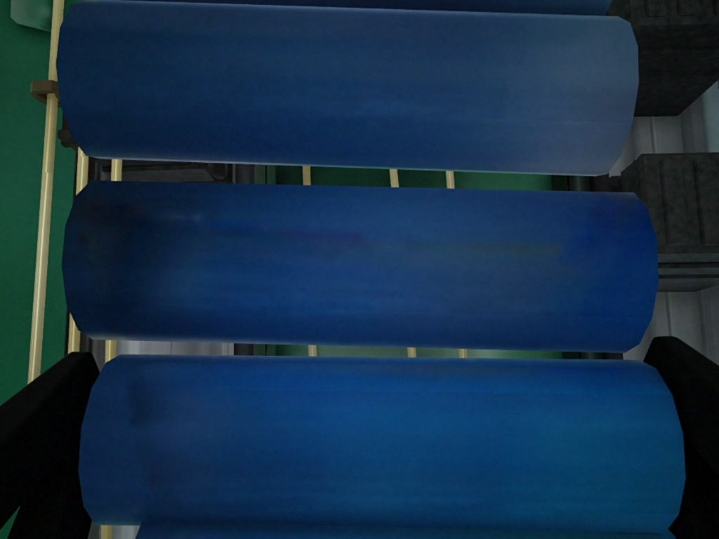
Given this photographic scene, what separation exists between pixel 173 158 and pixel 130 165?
0.100 metres

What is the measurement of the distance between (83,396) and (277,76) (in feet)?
0.179

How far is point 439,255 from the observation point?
0.287ft

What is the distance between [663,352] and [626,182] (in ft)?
0.340

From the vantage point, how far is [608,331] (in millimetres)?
91

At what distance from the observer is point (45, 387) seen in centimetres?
8.5

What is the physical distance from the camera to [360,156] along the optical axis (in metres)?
0.099

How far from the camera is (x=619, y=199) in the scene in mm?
93

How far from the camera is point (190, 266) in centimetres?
8.7

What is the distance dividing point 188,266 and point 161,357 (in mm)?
17

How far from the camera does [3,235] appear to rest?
0.795 feet

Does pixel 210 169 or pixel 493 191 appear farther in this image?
pixel 210 169

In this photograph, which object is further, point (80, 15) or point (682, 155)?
point (682, 155)

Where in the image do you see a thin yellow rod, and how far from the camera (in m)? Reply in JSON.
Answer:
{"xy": [50, 163], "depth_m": 0.172}

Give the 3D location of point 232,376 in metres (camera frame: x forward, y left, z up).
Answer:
(0.090, 0.018, -0.015)

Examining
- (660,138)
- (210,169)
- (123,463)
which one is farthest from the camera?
(660,138)

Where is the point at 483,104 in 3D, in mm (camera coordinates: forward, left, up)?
(92, -18, 24)

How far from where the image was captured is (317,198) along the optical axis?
9.2 centimetres
